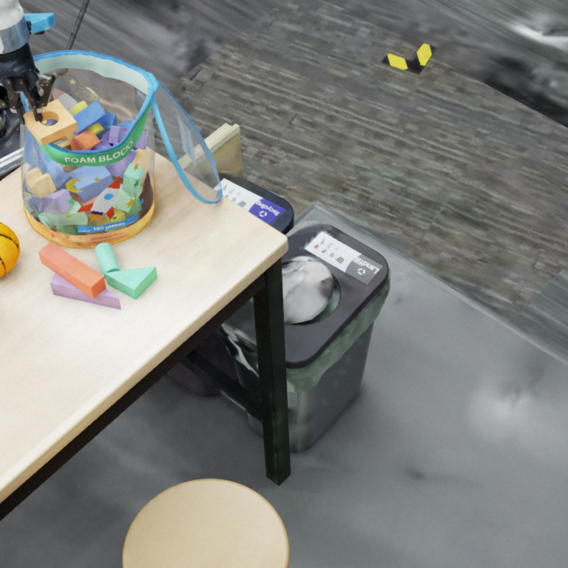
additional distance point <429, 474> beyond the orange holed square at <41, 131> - 1.04 meters.
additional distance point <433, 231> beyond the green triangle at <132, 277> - 1.39 meters.
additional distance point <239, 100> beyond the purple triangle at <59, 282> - 1.79 meters.
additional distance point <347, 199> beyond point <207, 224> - 1.35 meters.
